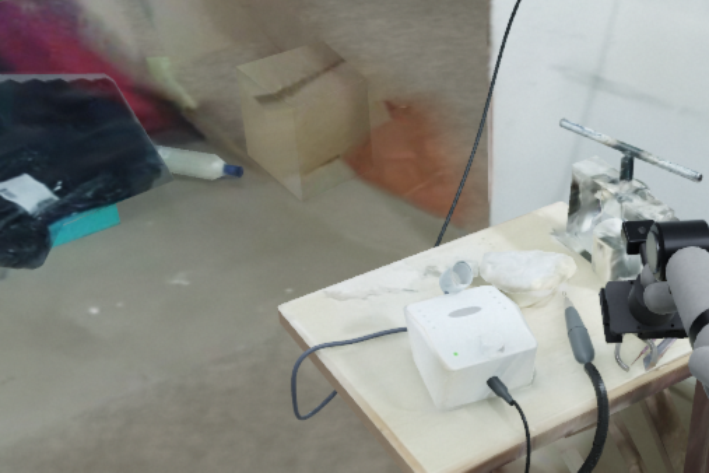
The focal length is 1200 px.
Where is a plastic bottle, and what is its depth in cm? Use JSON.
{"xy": [186, 160], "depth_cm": 307.3}
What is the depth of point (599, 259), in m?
1.639
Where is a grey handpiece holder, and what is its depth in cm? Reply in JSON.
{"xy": [456, 283], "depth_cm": 146.7}
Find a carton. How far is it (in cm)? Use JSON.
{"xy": [316, 135], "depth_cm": 294.7}
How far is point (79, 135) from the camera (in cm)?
300.2
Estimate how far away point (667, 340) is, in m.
1.533
